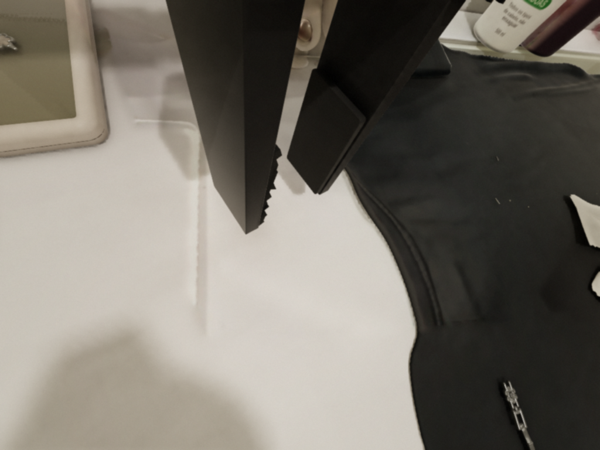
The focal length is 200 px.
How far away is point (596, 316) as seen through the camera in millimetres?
167

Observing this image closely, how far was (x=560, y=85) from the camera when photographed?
0.29 metres

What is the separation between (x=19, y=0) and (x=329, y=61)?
241 mm

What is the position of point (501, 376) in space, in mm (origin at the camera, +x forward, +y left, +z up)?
(136, -138, -104)

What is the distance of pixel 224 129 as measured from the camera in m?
0.04

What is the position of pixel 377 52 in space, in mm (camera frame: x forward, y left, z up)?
(55, -21, 48)

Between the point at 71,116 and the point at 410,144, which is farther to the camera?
the point at 410,144

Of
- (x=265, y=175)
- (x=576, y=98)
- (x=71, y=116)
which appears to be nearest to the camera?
(x=265, y=175)

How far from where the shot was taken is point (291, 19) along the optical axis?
1.01 inches

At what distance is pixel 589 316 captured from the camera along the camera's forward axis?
166mm

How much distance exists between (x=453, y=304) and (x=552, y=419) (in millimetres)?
93

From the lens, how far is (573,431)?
0.437 ft

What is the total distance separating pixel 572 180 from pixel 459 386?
0.887ft

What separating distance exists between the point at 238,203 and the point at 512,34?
429 mm

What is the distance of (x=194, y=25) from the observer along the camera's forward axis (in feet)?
0.11

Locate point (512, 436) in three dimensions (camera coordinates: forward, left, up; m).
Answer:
(0.125, -0.134, -0.133)

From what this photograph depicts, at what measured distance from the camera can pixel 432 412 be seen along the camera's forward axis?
0.12 metres

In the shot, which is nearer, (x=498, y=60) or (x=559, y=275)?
(x=559, y=275)

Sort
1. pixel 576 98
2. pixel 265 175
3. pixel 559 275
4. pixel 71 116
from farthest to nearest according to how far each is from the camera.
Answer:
1. pixel 576 98
2. pixel 559 275
3. pixel 71 116
4. pixel 265 175

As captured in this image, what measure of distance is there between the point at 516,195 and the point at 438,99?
0.13 metres

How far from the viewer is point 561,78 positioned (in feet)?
0.97

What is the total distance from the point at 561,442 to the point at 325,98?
0.835 feet

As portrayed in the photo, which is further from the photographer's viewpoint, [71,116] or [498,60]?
[498,60]
